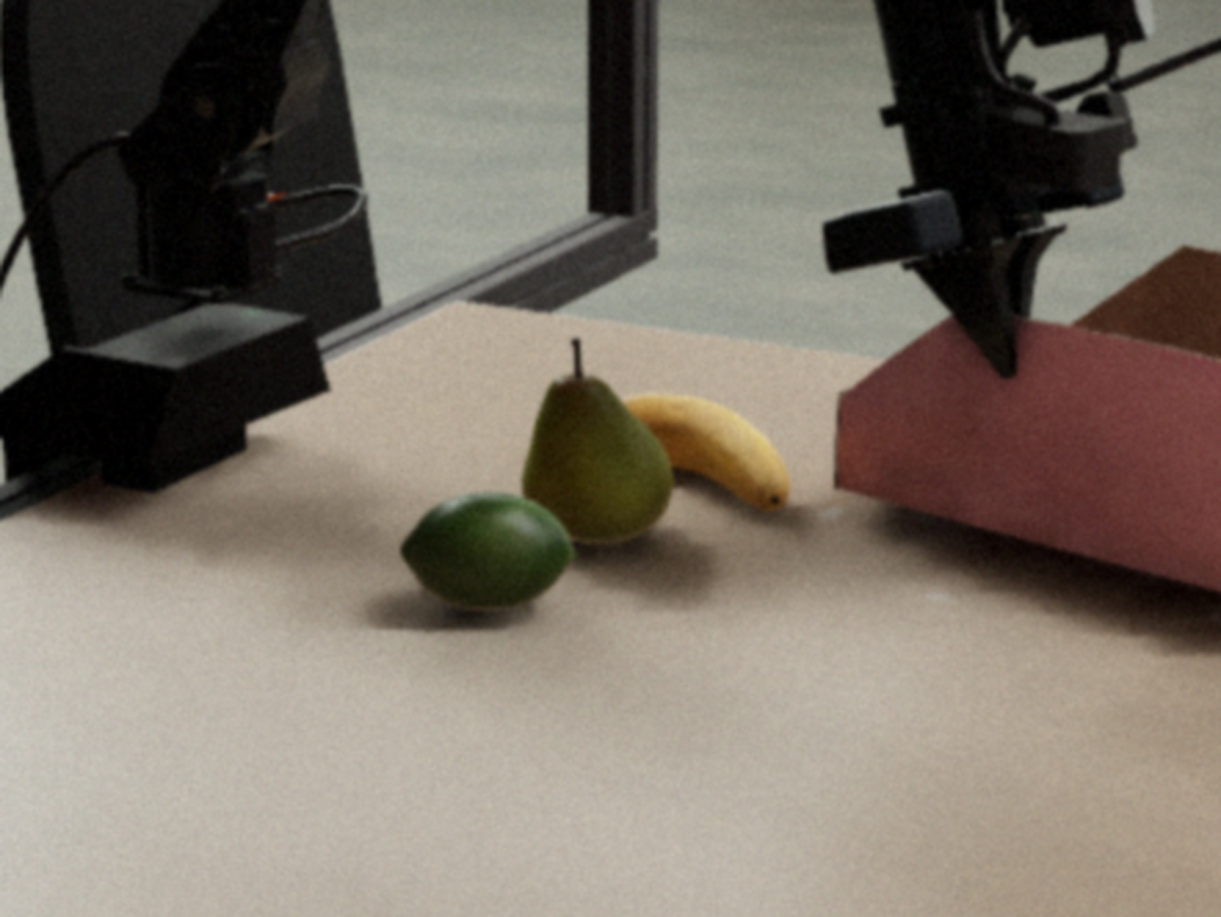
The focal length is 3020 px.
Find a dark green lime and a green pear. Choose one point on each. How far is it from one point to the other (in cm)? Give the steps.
Dark green lime: at (473, 545), depth ≈ 143.1 cm
Green pear: at (600, 504), depth ≈ 153.2 cm
Offset across the image ≈ 5.9 cm
Depth offset = 153.2 − 143.1 = 10.1 cm
Total distance = √(offset across the image² + depth offset²) = √(5.9² + 10.1²) = 11.7 cm
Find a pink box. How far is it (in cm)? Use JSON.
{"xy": [1169, 473], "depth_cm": 147.6}
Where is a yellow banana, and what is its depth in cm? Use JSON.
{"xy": [727, 443], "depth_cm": 163.0}
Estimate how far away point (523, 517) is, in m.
1.442
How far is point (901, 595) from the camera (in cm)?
150.2
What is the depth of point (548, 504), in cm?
153.7
